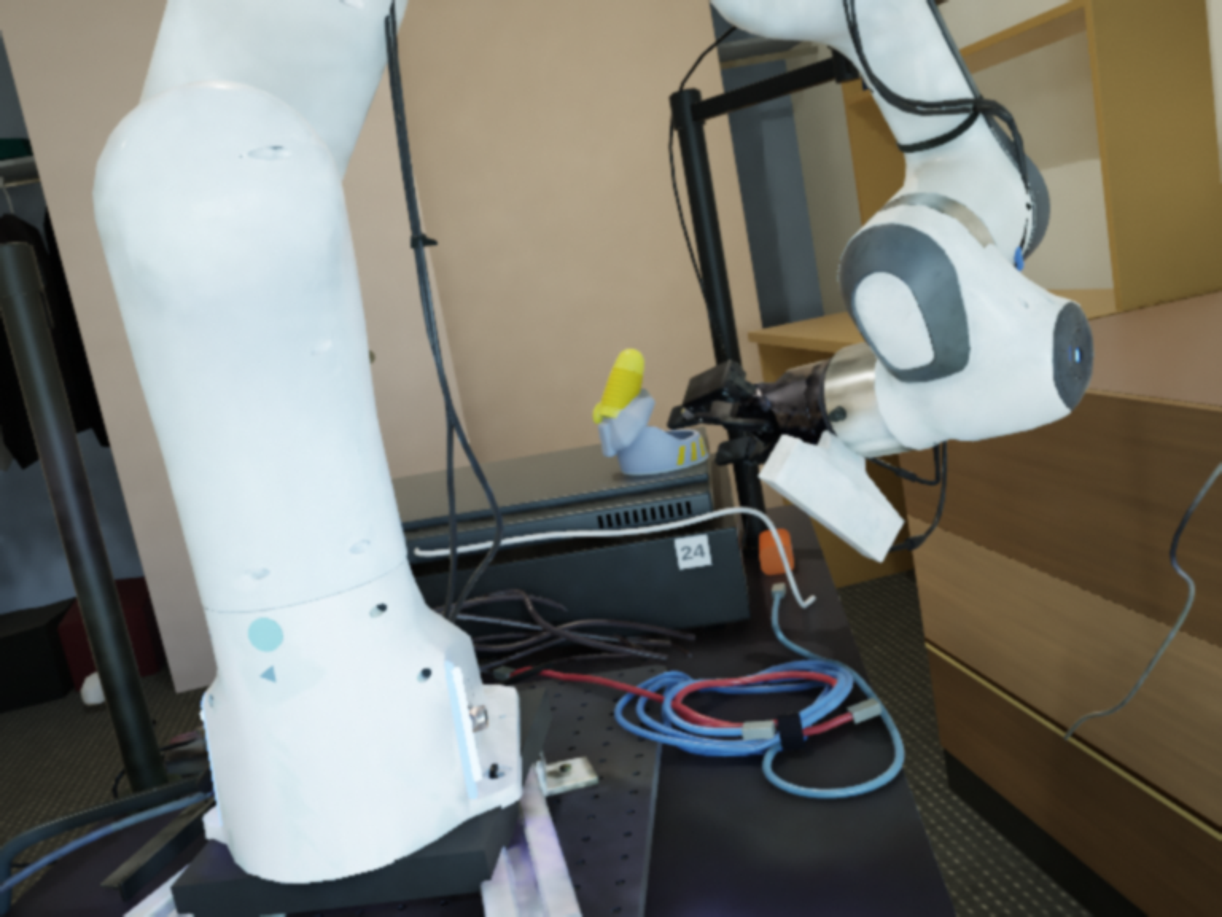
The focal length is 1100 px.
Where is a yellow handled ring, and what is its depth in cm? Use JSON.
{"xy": [622, 425], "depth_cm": 102.8}
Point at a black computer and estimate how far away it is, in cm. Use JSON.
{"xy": [614, 499], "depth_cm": 101.2}
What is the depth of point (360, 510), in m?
0.558
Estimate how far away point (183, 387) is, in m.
0.508
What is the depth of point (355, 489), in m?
0.556
